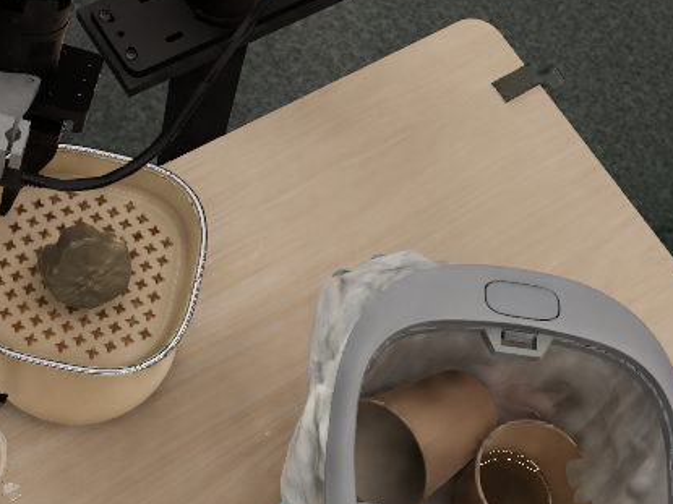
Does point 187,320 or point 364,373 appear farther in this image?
point 187,320

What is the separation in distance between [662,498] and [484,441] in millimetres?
117

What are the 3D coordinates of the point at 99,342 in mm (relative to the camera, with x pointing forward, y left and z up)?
(764, 143, -55)

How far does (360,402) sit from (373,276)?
3.75 inches

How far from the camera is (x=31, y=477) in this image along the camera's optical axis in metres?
0.828

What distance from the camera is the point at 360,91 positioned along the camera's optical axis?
99.9cm

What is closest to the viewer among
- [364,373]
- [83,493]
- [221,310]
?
[364,373]

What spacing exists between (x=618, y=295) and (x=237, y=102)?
2.835 feet

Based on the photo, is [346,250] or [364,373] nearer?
[364,373]

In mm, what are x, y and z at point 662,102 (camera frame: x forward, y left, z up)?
(1862, -481, 220)

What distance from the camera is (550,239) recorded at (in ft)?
3.210

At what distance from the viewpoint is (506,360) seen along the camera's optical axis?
762mm

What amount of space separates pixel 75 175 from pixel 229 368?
17.9 cm

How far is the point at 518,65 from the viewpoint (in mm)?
1039

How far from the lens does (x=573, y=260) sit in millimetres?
975

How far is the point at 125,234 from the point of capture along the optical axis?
79.6cm

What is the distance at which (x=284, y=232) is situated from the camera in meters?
0.936
